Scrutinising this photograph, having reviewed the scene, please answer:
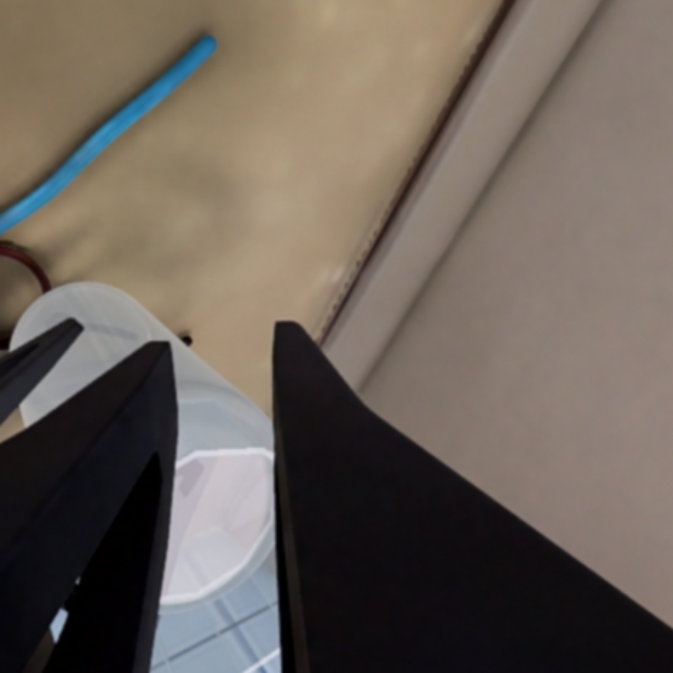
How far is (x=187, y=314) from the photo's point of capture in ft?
1.481

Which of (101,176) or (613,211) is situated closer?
(101,176)

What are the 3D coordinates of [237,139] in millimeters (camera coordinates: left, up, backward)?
(48, 95, -374)

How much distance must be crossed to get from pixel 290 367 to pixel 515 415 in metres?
0.522

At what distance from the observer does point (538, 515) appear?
585 mm

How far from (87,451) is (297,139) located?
0.357 meters

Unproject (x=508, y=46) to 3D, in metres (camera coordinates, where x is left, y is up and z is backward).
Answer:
(-0.096, 0.163, -0.446)

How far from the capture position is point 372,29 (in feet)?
1.245

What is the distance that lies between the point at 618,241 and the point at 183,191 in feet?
0.909

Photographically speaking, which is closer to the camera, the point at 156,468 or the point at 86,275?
the point at 156,468

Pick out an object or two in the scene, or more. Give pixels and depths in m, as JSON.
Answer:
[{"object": "light blue pipe cleaner", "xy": [100, 139], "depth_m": 0.310}]

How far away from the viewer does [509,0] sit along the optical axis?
42.2 cm

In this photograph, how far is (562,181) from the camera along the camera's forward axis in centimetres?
51.3

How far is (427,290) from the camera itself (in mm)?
605

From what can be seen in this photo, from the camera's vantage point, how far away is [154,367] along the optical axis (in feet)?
0.286

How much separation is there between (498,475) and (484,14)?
1.083 ft

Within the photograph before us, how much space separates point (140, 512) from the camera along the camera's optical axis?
89 mm

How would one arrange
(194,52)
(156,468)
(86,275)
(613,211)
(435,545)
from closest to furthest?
(435,545) < (156,468) < (194,52) < (86,275) < (613,211)
